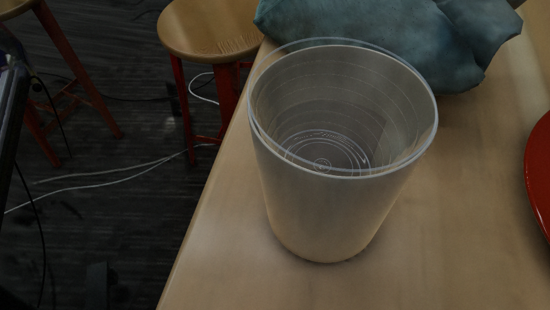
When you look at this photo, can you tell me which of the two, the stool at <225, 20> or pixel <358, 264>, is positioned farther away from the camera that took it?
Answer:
the stool at <225, 20>
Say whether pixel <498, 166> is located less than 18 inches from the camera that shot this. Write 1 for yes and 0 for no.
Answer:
1
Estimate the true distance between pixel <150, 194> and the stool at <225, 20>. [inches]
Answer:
roughly 29.9 inches
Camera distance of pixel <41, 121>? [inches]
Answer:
roughly 65.8 inches
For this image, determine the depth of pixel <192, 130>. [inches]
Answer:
roughly 64.7 inches
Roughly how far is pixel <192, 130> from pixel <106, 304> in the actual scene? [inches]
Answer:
roughly 31.9 inches
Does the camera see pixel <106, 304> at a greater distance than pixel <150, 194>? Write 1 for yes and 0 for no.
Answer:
0
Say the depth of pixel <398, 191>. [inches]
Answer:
roughly 7.9 inches
